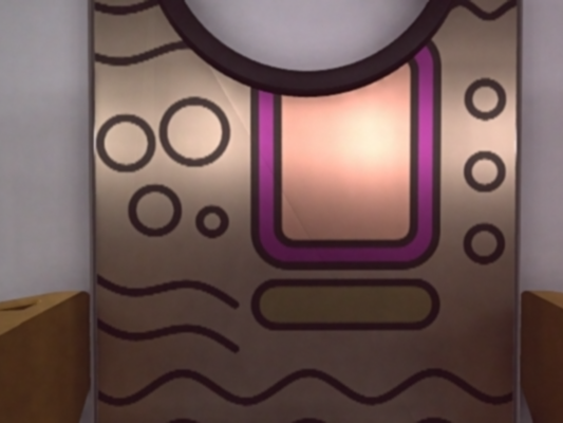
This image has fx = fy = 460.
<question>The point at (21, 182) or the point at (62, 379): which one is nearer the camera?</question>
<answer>The point at (62, 379).</answer>
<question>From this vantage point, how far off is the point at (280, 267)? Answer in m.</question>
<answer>0.08 meters.</answer>
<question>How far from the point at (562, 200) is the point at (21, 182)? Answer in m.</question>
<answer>0.11 meters.</answer>
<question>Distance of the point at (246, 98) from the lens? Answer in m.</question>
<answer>0.08 meters.</answer>
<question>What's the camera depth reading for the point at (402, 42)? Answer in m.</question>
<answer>0.08 meters.</answer>
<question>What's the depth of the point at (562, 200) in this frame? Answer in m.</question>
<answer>0.09 meters.</answer>
